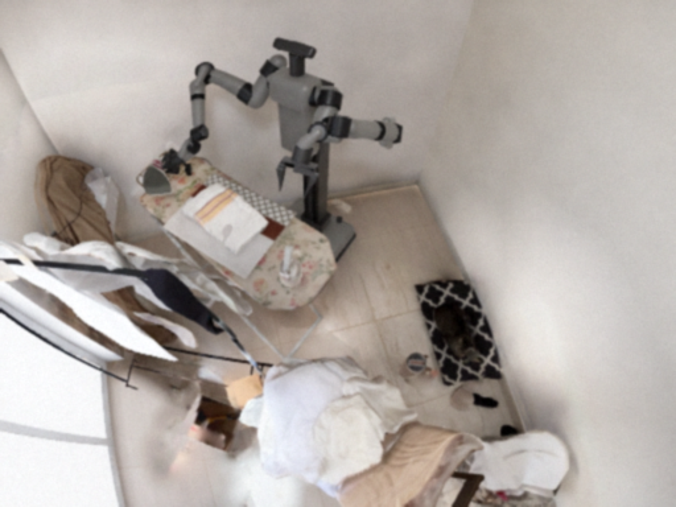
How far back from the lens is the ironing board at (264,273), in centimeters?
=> Roughly 125.4 centimetres from the viewpoint.
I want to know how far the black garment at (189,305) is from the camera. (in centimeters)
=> 68.8 centimetres or so.
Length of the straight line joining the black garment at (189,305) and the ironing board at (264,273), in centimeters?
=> I'd say 56.9 centimetres.
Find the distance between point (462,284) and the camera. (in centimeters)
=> 228.3 centimetres.
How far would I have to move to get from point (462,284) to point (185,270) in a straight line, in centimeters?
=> roughly 198.5 centimetres
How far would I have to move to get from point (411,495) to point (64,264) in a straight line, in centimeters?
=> Estimated: 105.8 centimetres.
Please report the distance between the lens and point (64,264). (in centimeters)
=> It's roughly 58.9 centimetres from the lens.
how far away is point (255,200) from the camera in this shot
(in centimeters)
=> Around 141.9 centimetres.
